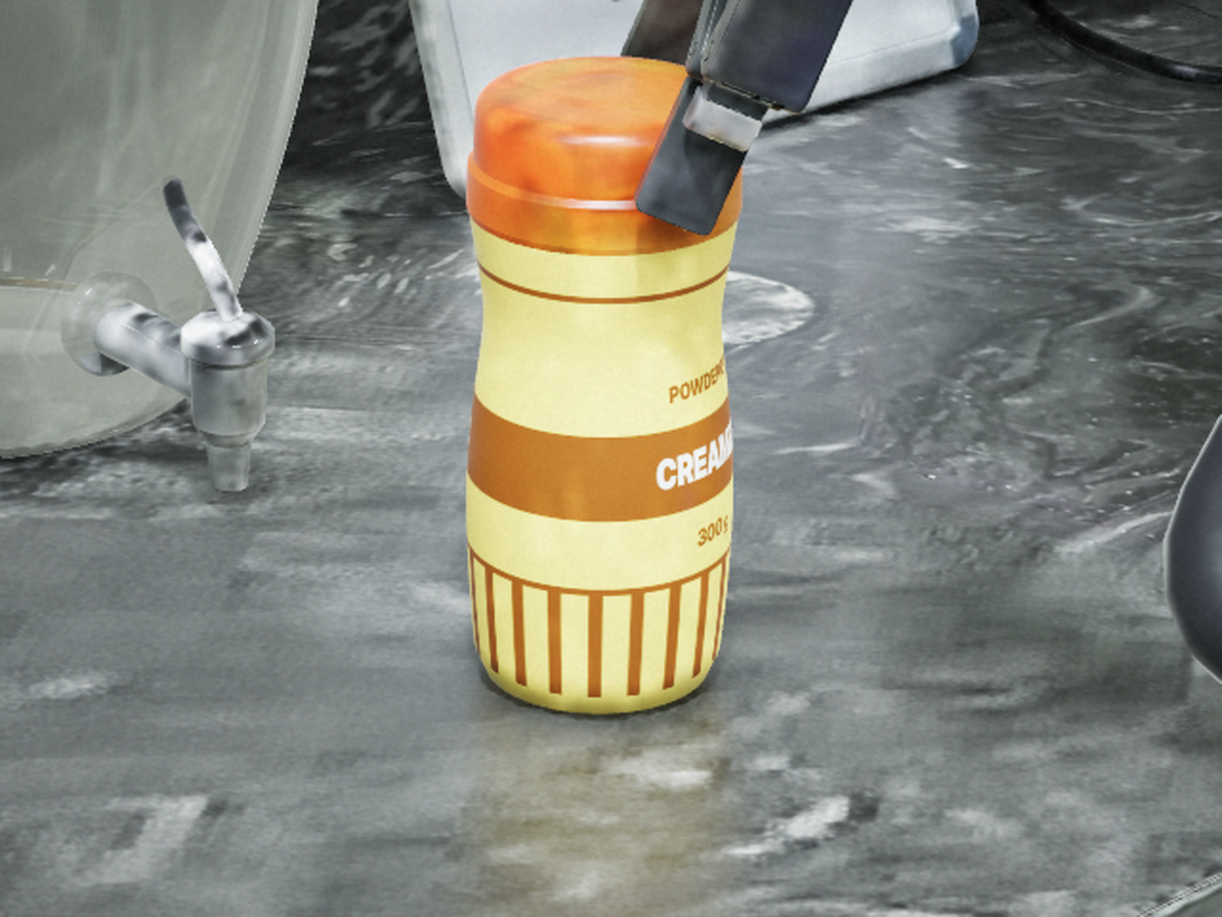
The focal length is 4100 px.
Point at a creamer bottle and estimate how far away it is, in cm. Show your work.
Position in the image: (568, 411)
Edges: (467, 465), (732, 469)
Apparent size = sqrt((732 - 467)^2 + (469 - 465)^2) = 265 px
Real size: about 7.2 cm
Depth = focal length * real size / apparent size = 4100 * 7.2 / 265 = 111.4 cm
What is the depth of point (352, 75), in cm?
157.0
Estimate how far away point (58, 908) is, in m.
1.035
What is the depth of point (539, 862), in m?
1.060
